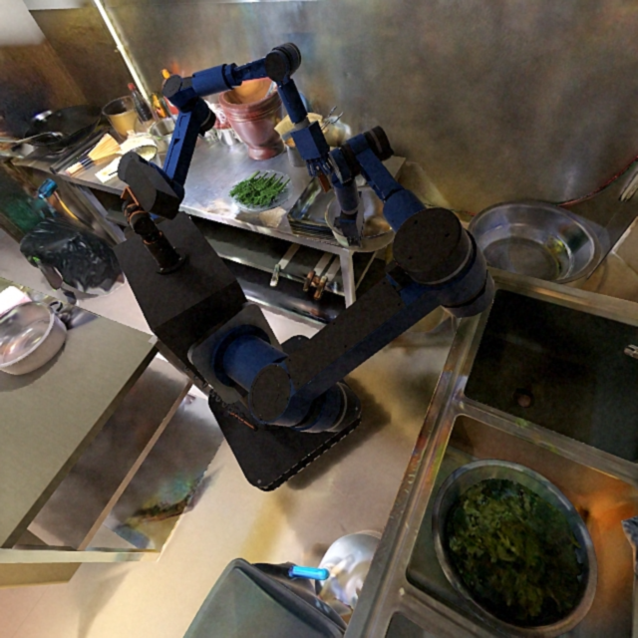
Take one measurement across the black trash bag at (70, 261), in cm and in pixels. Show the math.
Actual size ≈ 41.7 cm
Endpoints: (48, 281), (99, 236)
Size in the image = √((99 - 48)² + (281 - 236)²) = 68 px
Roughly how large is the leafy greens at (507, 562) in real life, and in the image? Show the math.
Actual size ≈ 29.4 cm
Endpoints: (479, 600), (551, 504)
Size in the image = √((551 - 479)² + (600 - 504)²) = 120 px
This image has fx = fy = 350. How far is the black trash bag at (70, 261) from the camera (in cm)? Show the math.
Distance = focal length · actual size / size in the image = 350 · 41.7 / 68 = 214.6 cm
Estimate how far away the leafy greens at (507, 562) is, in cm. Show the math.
Distance = focal length · actual size / size in the image = 350 · 29.4 / 120 = 85.8 cm
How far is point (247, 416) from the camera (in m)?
1.427
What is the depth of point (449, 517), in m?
0.927
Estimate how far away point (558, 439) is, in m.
0.841
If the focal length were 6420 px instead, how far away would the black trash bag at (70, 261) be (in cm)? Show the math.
Distance = focal length · actual size / size in the image = 6420 · 41.7 / 68 = 3937.0 cm
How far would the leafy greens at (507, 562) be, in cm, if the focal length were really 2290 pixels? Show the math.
Distance = focal length · actual size / size in the image = 2290 · 29.4 / 120 = 561.0 cm
